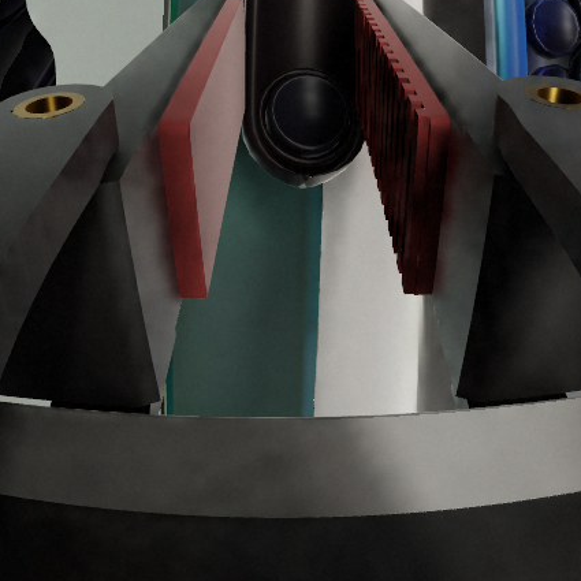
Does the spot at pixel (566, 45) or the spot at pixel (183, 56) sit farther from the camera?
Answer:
The spot at pixel (566, 45).
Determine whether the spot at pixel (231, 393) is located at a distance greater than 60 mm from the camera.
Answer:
Yes.
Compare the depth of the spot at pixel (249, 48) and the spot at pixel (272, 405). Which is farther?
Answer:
The spot at pixel (272, 405).
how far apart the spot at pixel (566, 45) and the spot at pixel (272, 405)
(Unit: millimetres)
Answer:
115 mm.
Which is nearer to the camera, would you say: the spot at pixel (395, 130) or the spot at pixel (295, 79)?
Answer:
The spot at pixel (395, 130).
